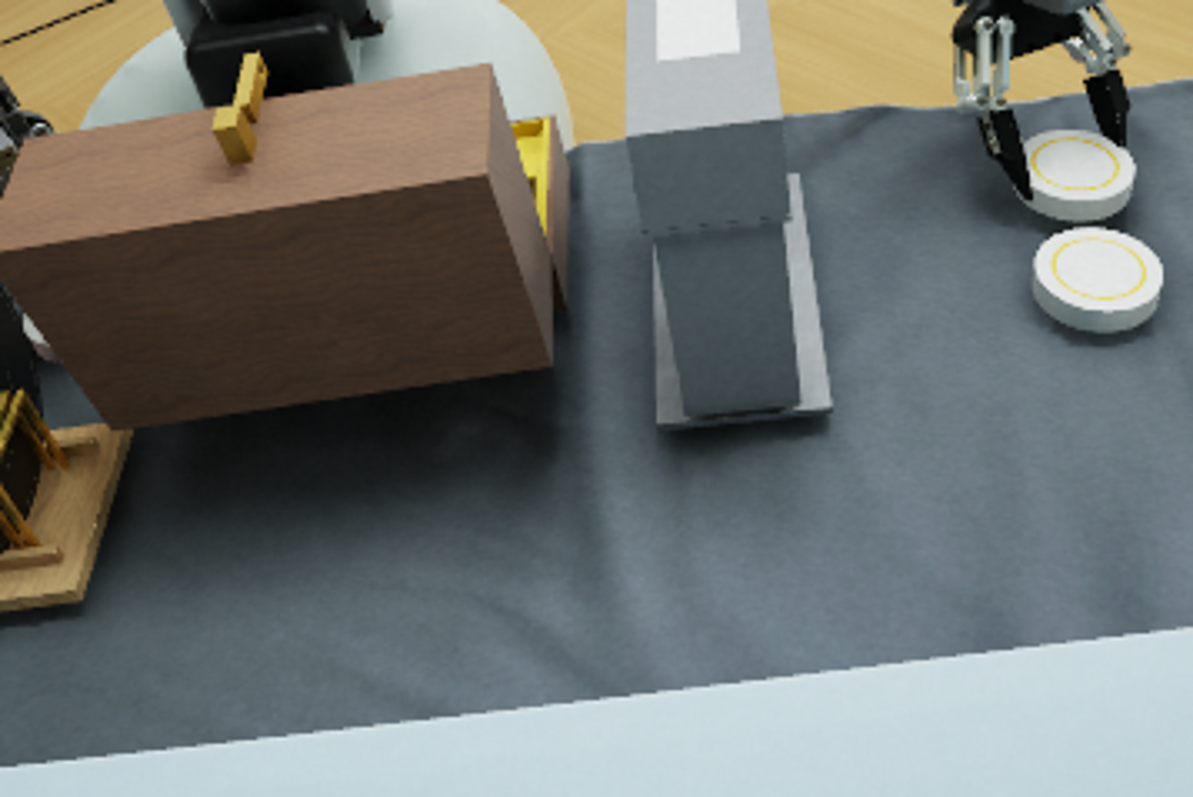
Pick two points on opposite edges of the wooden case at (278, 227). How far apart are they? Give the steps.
Physical size: about 19.0 cm
Edges: (253, 53), (304, 402)
Size in pixels = sqrt((304 - 253)^2 + (402 - 53)^2) = 353 px
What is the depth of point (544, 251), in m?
0.82
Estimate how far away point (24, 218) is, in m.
0.71
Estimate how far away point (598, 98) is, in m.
1.77
